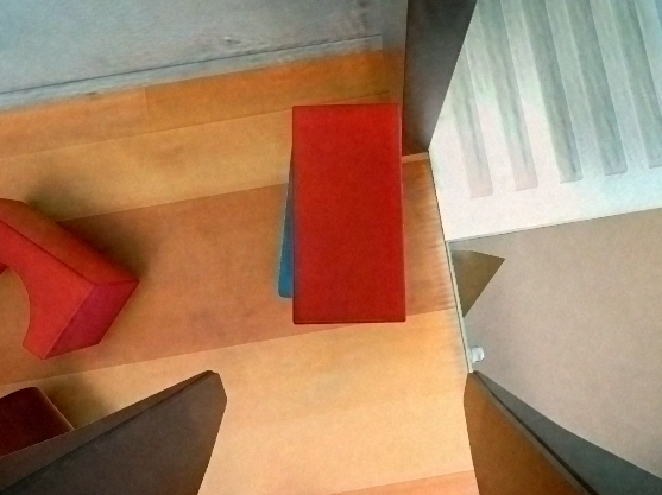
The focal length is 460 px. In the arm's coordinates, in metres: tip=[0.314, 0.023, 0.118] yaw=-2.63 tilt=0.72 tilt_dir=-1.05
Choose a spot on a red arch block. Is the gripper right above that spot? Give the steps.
Red arch block: pixel (14, 235)
Spot straight below the gripper: (361, 333)
Error right in the image ≈ -0.115 m
Error up in the image ≈ 0.037 m
Image right, in the arm's axes = (cos(yaw), sin(yaw)) = (cos(-2.63), sin(-2.63)) = (-0.872, -0.490)
Image up, in the arm's axes = (-sin(yaw), cos(yaw)) = (0.490, -0.872)
Move = error right × image right + error up × image up = -0.115 × (-0.872, -0.490) + 0.037 × (0.490, -0.872) = (0.118, 0.024) m
Goal = tip + move = (0.314, 0.023) + (0.118, 0.024) = (0.432, 0.047) m
Distance to move = √(0.118² + 0.024²) = 0.120 m
Lined up (within 0.02 m)? 0.120 ≥ 0.02, so no
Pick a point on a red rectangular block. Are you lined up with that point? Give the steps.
Red rectangular block: pixel (345, 223)
Spot straight below the gripper: (361, 333)
Error right in the image ≈ -0.001 m
Error up in the image ≈ 0.039 m
Image right, in the arm's axes = (cos(yaw), sin(yaw)) = (cos(-2.63), sin(-2.63)) = (-0.872, -0.490)
Image up, in the arm's axes = (-sin(yaw), cos(yaw)) = (0.490, -0.872)
Move = error right × image right + error up × image up = -0.001 × (-0.872, -0.490) + 0.039 × (0.490, -0.872) = (0.020, -0.034) m
Goal = tip + move = (0.314, 0.023) + (0.020, -0.034) = (0.334, -0.011) m
Distance to move = √(0.020² + (-0.034)²) = 0.039 m
Lined up (within 0.02 m)? 0.039 ≥ 0.02, so no
